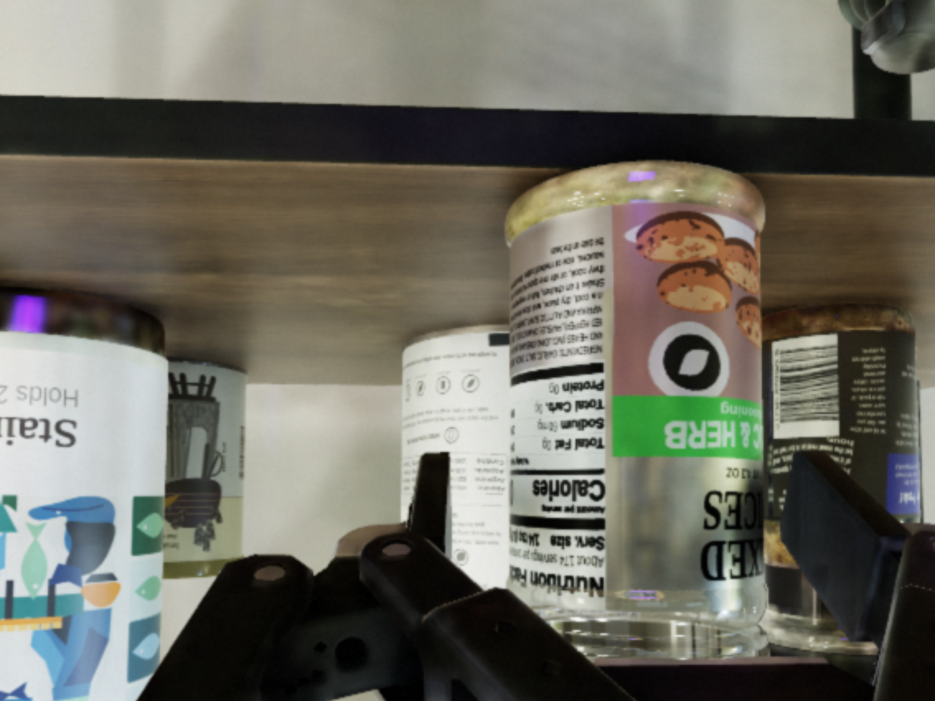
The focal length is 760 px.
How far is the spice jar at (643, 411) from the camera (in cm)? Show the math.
Real size: about 5.0 cm
Edge pixels: (509, 413), (761, 411)
Apparent size = sqrt((761 - 509)^2 + (413 - 411)^2) = 252 px
Depth = focal length * real size / apparent size = 760 * 5.0 / 252 = 15.1 cm
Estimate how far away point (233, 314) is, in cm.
26.9
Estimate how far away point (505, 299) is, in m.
0.25
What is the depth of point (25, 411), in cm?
22.8
